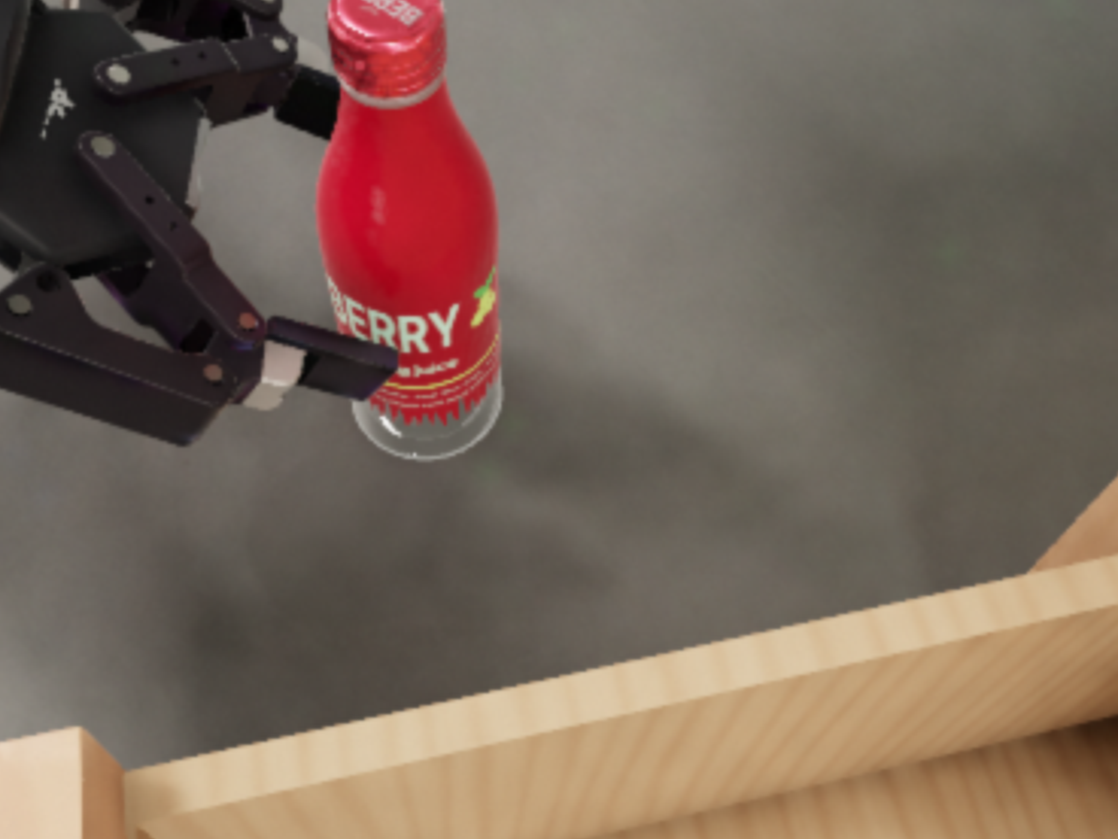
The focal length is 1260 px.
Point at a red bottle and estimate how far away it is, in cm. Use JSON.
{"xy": [405, 159], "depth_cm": 32.1}
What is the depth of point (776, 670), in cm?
25.9
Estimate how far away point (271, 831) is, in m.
0.27
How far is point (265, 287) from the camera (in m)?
0.48
